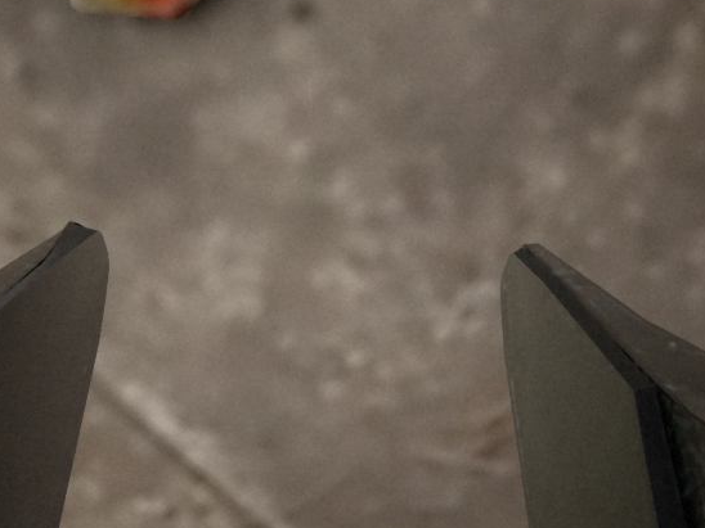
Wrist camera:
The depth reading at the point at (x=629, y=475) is 9.3 cm.
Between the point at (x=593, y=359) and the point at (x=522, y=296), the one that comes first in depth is the point at (x=593, y=359).
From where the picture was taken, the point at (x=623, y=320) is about 11.0 cm away.
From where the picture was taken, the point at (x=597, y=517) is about 10.3 cm away.
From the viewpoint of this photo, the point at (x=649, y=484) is 8.8 cm away.
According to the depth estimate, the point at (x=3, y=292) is 10.9 cm from the camera.
